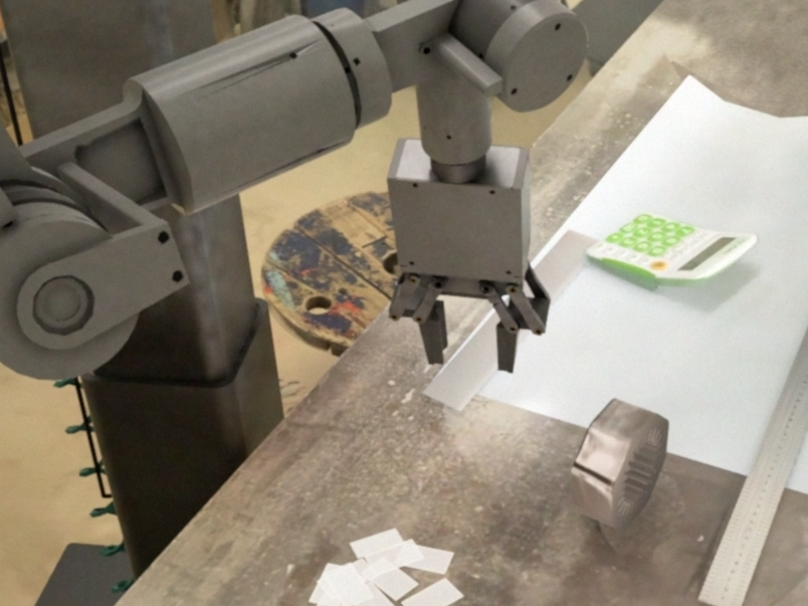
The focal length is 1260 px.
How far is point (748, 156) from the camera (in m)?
1.518
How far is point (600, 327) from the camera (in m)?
1.246
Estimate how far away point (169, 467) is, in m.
1.136
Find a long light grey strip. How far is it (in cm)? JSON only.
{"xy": [482, 364], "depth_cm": 119.8}
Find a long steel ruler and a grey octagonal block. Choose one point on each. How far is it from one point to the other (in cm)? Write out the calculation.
Long steel ruler: pixel (730, 586), depth ≈ 96.2 cm
Grey octagonal block: pixel (628, 468), depth ≈ 97.6 cm
Difference across the image ≈ 11.7 cm
Depth difference = 97.6 - 96.2 = 1.4 cm
Total distance = √(difference across the image² + depth difference²) = √(11.7² + 1.4²) = 11.8 cm
